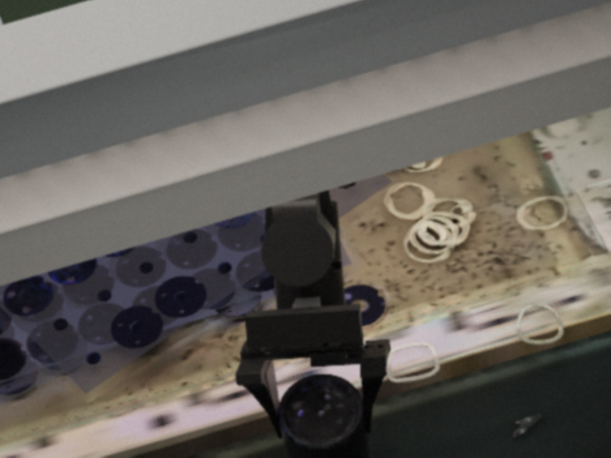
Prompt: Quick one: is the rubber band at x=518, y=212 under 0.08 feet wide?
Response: No

